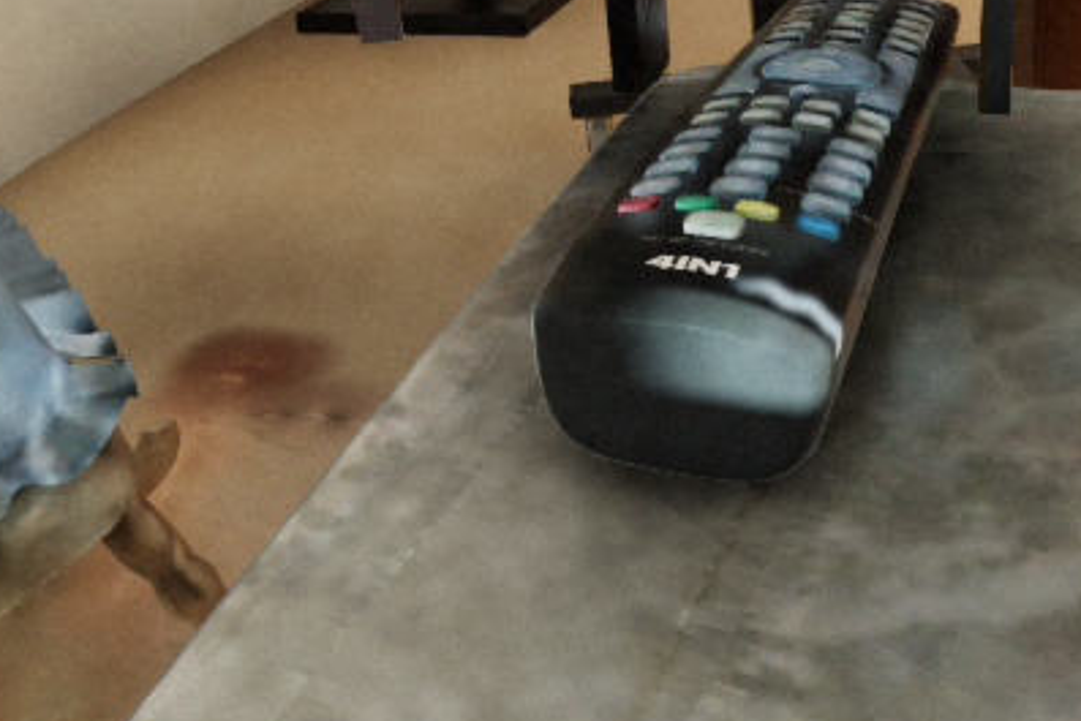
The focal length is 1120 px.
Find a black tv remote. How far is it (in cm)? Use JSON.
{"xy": [679, 333], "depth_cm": 14.6}
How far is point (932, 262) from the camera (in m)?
0.21
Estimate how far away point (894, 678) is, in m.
0.12
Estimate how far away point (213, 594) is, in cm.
51.6
